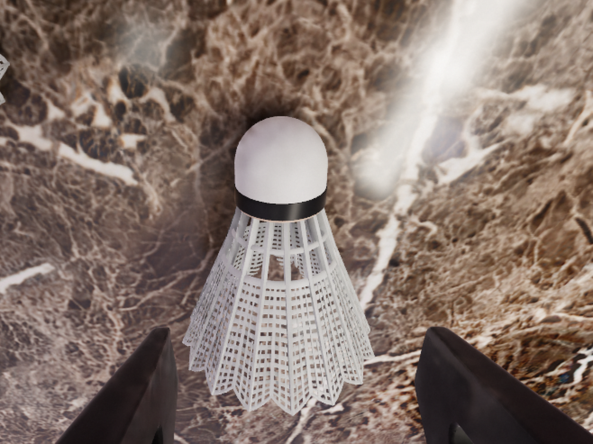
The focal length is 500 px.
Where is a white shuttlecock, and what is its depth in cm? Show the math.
Position in the image: (289, 167)
Edge pixels: (234, 167), (295, 414)
Span in pixels = sqrt((295 - 234)**2 + (414 - 167)**2) = 254 px
True span ~ 7.1 cm
Distance = focal length * true span / span in pixels = 500 * 7.1 / 254 = 14.0 cm
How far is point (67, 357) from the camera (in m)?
0.22
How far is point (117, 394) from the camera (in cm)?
6.2
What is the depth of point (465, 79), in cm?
14.0
